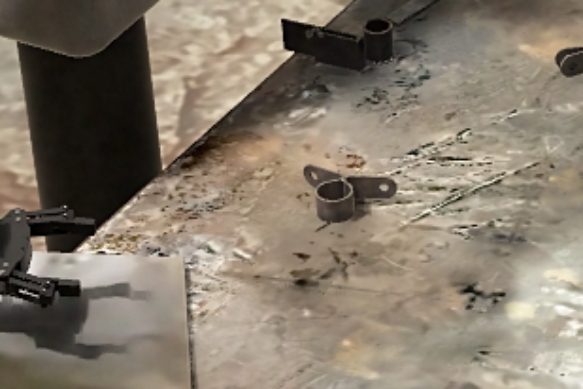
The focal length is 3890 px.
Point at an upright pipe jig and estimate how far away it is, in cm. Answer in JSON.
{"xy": [317, 40], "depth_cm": 396.3}
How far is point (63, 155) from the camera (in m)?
3.91
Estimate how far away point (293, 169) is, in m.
3.83
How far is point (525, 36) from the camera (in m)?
4.01
